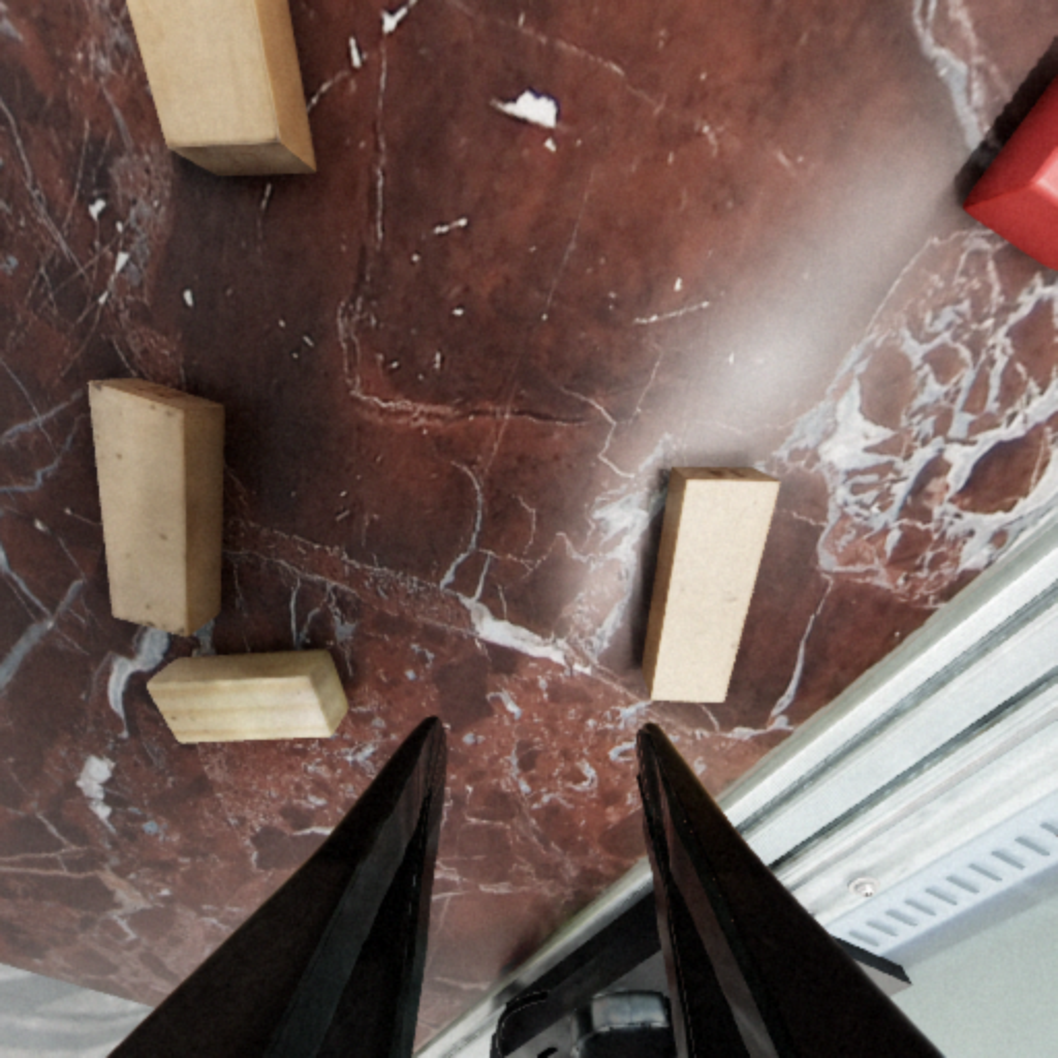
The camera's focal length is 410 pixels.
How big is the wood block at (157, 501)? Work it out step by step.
Actual size ≈ 7.6 cm
Edges: (157, 384), (157, 630)
Size in pixels = 630 - 384 = 246 px
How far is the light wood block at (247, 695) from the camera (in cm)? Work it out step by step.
Actual size ≈ 3.1 cm
Edges: (245, 653), (250, 739)
Size in pixels = √((250 - 245)² + (739 - 653)²) = 86 px
Depth = focal length × actual size / size in pixels = 410 × 3.1 / 86 = 14.8 cm
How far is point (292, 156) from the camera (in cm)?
8.7
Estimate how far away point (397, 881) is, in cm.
7.7
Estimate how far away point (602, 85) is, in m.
0.087
